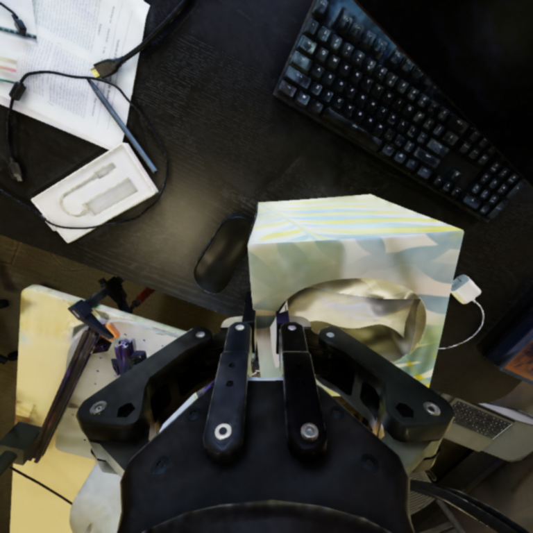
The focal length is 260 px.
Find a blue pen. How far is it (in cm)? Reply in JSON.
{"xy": [146, 159], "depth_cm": 45.3}
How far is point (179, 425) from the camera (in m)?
0.087
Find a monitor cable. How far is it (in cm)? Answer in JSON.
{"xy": [111, 68], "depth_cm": 40.2}
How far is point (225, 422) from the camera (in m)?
0.082
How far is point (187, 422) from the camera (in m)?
0.088
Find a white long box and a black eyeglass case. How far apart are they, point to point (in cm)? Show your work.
White long box: at (94, 199), depth ~ 48.5 cm
Black eyeglass case: at (225, 243), depth ~ 46.9 cm
Gap across the image ~ 25.8 cm
Depth gap = 48.5 - 46.9 = 1.6 cm
Straight-line distance = sqrt(gap across the image**2 + depth gap**2) = sqrt(25.8**2 + 1.6**2) = 25.8 cm
